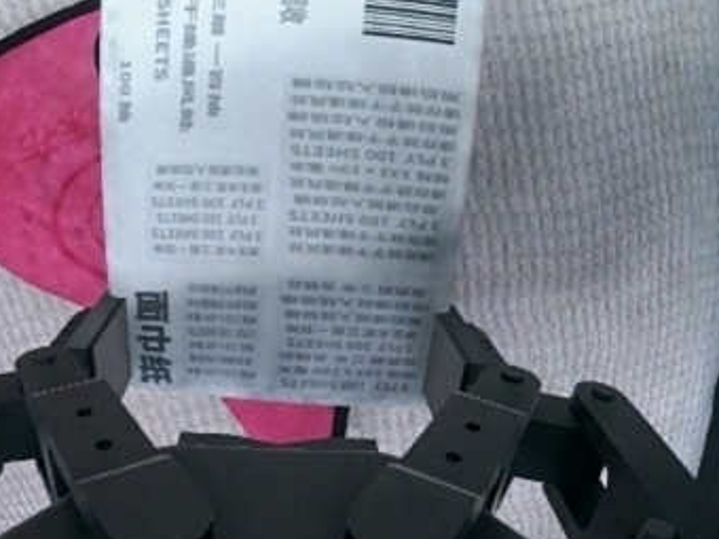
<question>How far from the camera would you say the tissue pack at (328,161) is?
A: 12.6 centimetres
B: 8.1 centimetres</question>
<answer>A</answer>
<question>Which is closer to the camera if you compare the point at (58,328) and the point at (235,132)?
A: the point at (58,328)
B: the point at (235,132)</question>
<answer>B</answer>
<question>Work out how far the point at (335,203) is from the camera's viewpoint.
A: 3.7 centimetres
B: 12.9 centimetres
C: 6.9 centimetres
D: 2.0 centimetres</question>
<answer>B</answer>
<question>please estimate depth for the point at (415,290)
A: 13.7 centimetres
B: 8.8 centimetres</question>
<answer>A</answer>
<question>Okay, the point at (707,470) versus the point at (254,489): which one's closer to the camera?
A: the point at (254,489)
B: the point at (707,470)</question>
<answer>A</answer>
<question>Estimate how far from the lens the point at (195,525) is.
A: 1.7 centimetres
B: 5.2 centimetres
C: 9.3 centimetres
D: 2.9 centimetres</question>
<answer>B</answer>
